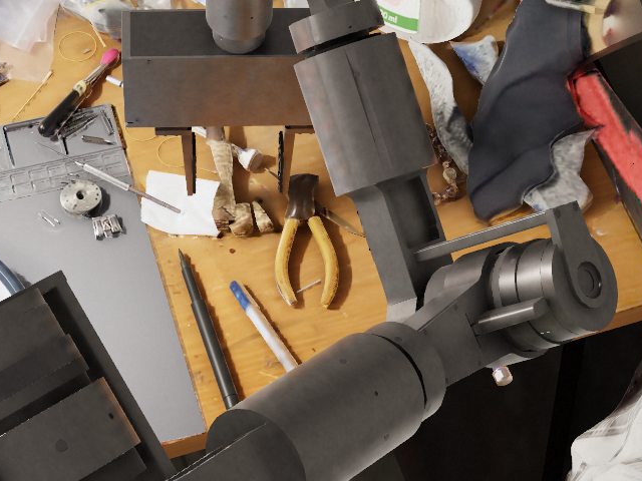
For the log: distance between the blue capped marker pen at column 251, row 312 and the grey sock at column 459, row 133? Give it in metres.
Just about 0.23 metres.

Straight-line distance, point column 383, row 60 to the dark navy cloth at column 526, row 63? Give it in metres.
Roughly 0.37 metres in a straight line.

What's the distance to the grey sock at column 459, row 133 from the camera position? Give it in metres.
It's about 2.08 metres away.

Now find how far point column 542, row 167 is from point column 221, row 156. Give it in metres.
roughly 0.25 metres

